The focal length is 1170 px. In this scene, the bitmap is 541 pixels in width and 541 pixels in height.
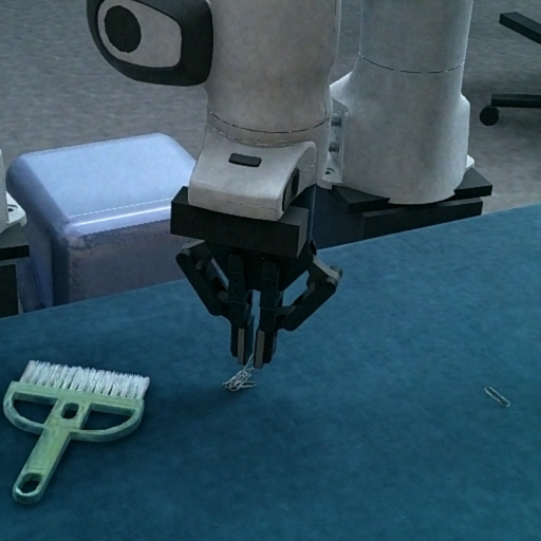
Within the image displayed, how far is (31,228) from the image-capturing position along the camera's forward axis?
1232 millimetres

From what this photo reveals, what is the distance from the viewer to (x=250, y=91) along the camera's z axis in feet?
2.550

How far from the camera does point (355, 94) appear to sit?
122.3 centimetres

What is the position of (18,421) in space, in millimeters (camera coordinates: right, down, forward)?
(-189, 113, 880)

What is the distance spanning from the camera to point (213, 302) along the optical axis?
2.970 feet

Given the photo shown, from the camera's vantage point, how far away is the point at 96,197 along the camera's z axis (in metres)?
1.213

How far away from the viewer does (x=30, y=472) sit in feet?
2.724

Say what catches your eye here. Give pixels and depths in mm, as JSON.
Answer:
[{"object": "green brush", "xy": [48, 452], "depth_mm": 850}]

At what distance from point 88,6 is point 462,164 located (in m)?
0.574

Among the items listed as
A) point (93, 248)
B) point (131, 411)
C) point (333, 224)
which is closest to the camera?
point (131, 411)

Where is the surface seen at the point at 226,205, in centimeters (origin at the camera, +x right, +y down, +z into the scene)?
(-2.9, -4.3, 76.9)

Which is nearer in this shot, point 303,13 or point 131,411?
point 303,13

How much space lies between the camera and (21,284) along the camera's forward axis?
4.112ft

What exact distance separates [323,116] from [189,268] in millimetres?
171

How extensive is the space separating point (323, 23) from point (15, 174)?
60.4cm

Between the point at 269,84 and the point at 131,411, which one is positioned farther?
the point at 131,411

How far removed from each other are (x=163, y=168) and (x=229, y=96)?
0.499m

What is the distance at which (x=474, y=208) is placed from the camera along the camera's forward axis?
1261 mm
